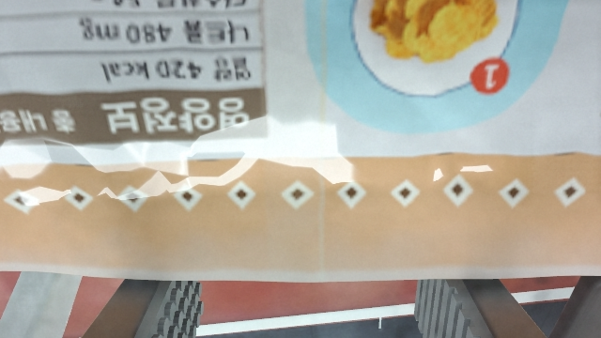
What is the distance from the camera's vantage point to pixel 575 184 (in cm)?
7.7

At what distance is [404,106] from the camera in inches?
2.72

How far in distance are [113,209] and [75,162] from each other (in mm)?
10

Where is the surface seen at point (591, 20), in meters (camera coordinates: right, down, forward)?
(0.040, -0.020, 0.063)

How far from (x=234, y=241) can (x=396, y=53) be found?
0.131 ft

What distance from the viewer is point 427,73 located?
0.066 meters

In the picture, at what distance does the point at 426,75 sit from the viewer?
0.066 m

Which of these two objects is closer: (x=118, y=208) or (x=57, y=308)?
(x=118, y=208)

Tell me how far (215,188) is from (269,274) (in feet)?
0.057

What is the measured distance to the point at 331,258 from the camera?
7.8cm

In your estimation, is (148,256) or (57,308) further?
(57,308)

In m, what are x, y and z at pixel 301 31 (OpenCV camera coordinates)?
(0.000, -0.019, 0.063)

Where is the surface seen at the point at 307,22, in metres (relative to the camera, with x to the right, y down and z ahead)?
(0.001, -0.020, 0.062)

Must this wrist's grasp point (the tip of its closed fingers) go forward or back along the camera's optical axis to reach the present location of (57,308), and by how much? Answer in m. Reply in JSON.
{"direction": "forward", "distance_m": 0.049}

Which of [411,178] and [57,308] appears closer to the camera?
[411,178]

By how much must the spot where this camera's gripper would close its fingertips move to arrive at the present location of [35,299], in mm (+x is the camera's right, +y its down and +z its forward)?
(-89, 20, 46)

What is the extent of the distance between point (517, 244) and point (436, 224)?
0.015m

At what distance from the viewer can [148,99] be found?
2.63 inches

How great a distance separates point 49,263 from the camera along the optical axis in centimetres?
8.2

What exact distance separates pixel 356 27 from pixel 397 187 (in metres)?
0.027

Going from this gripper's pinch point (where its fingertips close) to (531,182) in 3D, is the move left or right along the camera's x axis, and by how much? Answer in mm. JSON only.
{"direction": "right", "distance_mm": 36}

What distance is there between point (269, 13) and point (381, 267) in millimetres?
45

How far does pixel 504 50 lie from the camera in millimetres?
65

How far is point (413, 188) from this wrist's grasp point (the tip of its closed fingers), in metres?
0.039

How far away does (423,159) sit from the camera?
0.243 ft
